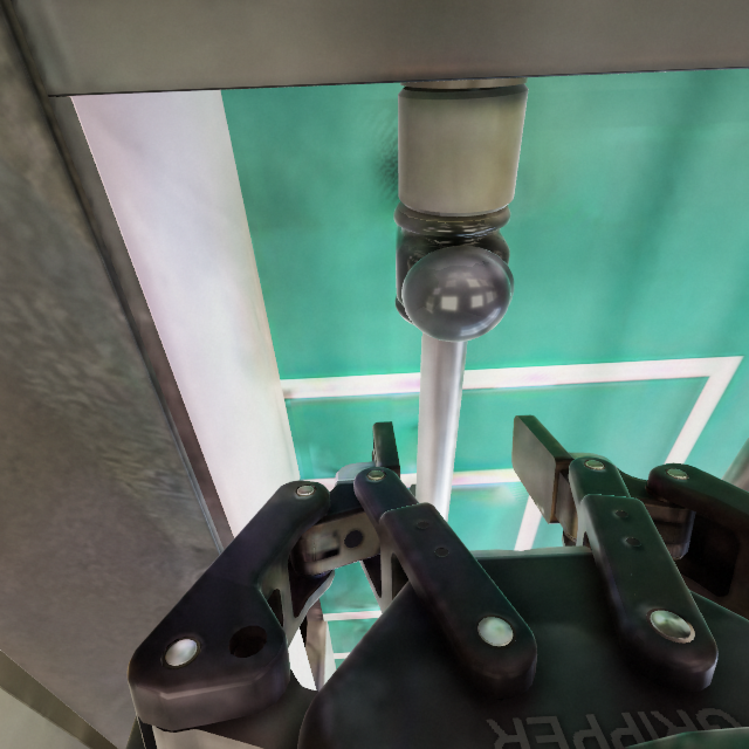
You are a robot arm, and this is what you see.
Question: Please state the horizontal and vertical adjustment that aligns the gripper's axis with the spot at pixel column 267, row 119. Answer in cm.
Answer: 7.0 centimeters left / 11.7 centimeters up.

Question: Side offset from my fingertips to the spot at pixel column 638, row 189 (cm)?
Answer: 9.2 centimeters right.

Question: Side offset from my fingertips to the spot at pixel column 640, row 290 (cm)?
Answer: 11.2 centimeters right.

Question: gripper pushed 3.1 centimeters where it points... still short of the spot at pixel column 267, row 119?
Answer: Yes.

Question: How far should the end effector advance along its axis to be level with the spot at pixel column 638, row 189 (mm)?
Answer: 62 millimeters.

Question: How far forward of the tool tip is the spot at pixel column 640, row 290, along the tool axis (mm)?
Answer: 80 millimeters.

